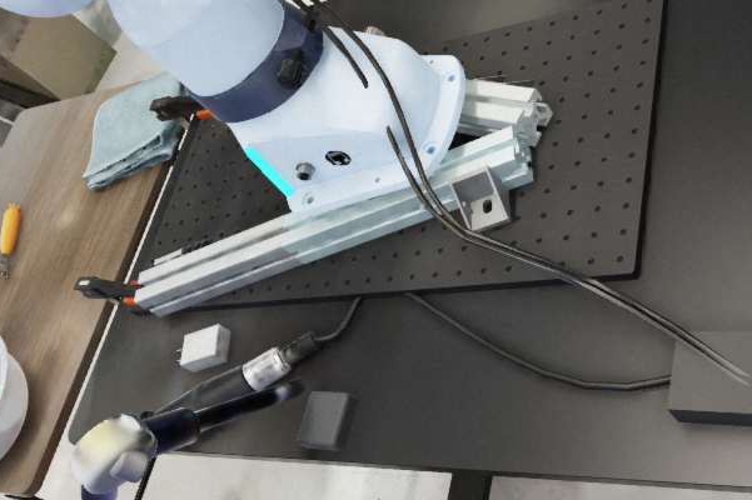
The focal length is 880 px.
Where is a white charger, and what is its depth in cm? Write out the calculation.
Pixel: (203, 344)
Opposite edges: (181, 356), (230, 340)
Apparent size = √((230 - 181)² + (356 - 340)²) = 52 px
True size ≈ 5.3 cm
Distance = focal length · true size / apparent size = 880 · 5.3 / 52 = 89.7 cm
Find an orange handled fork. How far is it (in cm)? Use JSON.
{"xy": [10, 238], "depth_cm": 129.1}
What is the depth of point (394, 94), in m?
0.756
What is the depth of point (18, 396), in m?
1.048
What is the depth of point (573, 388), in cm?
69.1
